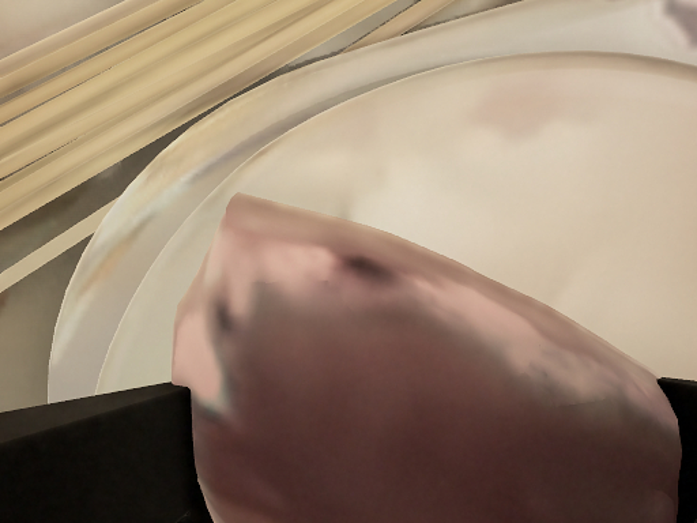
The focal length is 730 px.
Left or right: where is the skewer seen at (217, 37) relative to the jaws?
Left for the skewer seen at (217, 37).

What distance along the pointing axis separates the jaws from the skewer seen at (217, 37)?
70mm from the fingertips.

